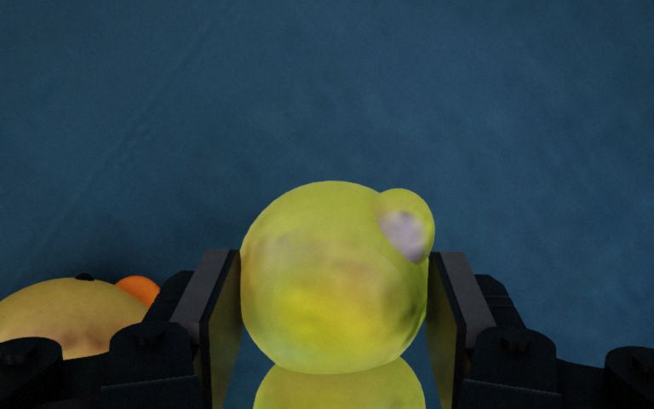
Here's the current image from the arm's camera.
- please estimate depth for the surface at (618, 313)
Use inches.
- 13.0 in
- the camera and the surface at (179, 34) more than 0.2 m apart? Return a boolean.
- True
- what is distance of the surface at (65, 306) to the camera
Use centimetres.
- 27.0 cm
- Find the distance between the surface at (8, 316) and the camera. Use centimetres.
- 26.9 cm
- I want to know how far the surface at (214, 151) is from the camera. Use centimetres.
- 31.3 cm
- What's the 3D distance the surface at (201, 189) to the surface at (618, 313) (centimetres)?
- 19.7 cm
